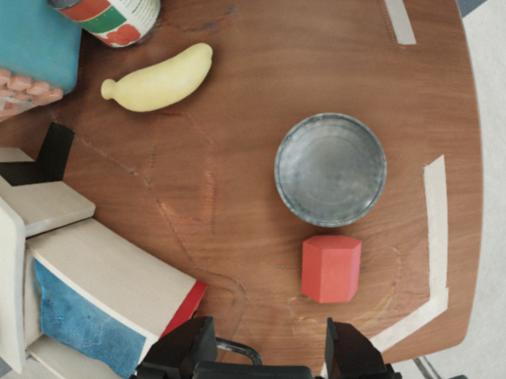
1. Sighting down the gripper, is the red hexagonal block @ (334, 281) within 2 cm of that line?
no
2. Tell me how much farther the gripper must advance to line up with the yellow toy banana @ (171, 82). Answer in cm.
7
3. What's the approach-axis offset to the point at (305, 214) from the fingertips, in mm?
46
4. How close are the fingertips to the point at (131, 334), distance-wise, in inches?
5
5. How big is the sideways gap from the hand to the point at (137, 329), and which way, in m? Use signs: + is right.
-0.08
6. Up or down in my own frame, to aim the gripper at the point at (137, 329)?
down
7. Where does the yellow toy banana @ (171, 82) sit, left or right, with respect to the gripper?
left
